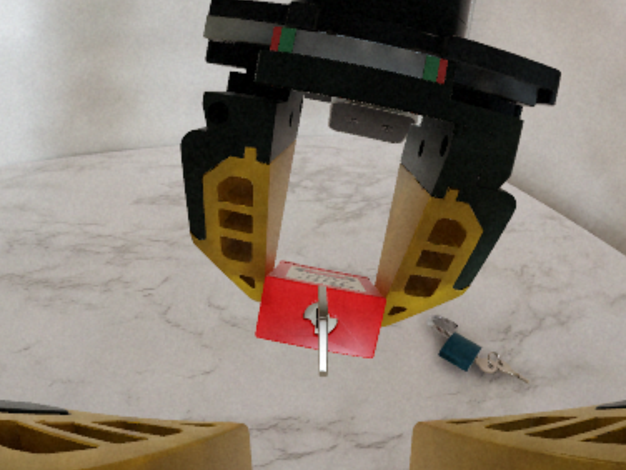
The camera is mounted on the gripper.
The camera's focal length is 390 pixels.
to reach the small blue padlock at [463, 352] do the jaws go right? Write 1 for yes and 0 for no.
1
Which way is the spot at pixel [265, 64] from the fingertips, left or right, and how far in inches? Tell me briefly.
For the spot at pixel [265, 64]: 0.6 inches to the left.
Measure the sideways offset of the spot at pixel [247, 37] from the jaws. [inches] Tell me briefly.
Just about 0.9 inches to the left.
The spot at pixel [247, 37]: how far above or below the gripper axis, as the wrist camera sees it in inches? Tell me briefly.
3.7 inches up in the tool frame.
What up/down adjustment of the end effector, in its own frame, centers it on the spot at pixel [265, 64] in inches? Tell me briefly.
A correction of 3.3 inches up.
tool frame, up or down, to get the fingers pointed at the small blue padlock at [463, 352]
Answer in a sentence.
In gripper coordinates, the vertical direction toward the small blue padlock at [463, 352] is down.
